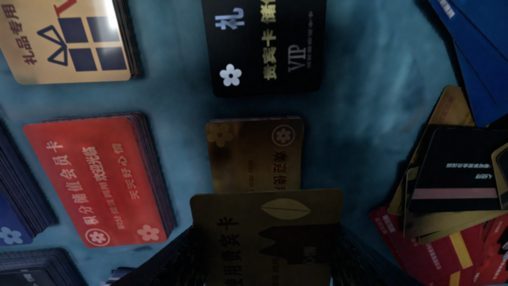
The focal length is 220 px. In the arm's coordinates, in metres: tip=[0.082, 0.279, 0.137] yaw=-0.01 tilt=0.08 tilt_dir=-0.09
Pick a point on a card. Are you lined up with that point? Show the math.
Card: pixel (487, 105)
Going straight down, the gripper lands at: (261, 177)
Gap right in the picture: about 0.128 m
Gap up in the picture: about 0.039 m
Picture right, in the arm's axes = (cos(yaw), sin(yaw)) = (cos(-0.01), sin(-0.01)) = (1.000, -0.010)
Picture up, in the arm's axes = (-sin(yaw), cos(yaw)) = (0.010, 1.000)
Move = gap right * picture right + gap up * picture up = 0.128 * (1.000, -0.010) + 0.039 * (0.010, 1.000) = (0.128, 0.038) m
Goal = tip + move = (0.082, 0.279) + (0.128, 0.038) = (0.210, 0.317) m
Distance to move = sqrt(0.128^2 + 0.038^2) = 0.134 m
Lined up (within 0.02 m)? 0.134 >= 0.02, so no
